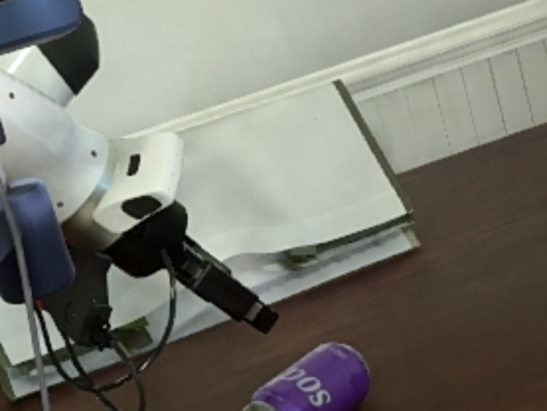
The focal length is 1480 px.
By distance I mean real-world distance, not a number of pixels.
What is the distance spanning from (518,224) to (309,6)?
1.560 ft

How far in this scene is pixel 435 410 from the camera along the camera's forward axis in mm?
1365

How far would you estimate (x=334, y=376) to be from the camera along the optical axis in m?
1.367

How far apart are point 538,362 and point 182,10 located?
2.711 ft

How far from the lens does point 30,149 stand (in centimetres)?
113.9

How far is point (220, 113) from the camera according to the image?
6.711 ft

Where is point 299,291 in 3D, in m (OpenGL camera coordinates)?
(0.030, -0.101, -1.755)

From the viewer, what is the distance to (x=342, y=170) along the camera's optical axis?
1804mm

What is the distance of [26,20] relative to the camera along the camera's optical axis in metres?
0.935

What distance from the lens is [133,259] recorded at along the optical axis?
4.027ft

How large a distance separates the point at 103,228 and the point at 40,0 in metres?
0.293

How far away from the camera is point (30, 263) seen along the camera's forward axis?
0.945m

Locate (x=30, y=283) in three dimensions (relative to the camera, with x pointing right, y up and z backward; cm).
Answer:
(-15.6, -5.0, -94.8)

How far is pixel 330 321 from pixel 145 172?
524 millimetres

